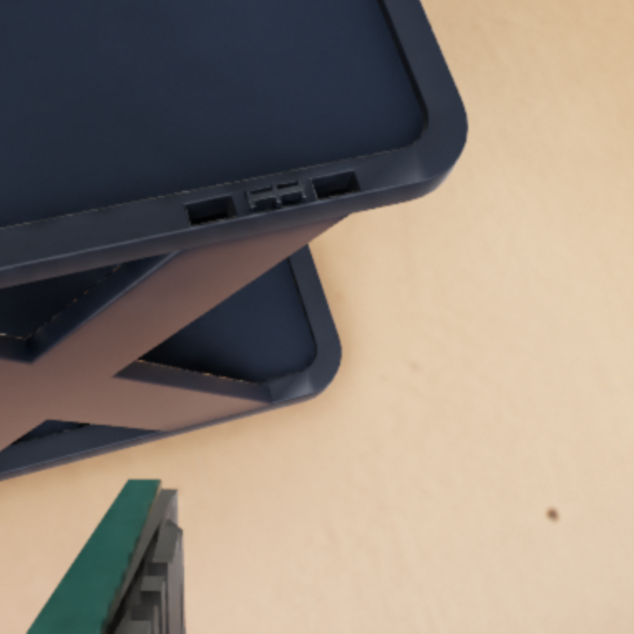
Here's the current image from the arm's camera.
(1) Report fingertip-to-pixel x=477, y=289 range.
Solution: 11.4 inches.
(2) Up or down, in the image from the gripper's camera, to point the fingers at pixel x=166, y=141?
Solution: Up.
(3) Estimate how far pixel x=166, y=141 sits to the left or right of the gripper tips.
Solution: Left: 1.9 inches.
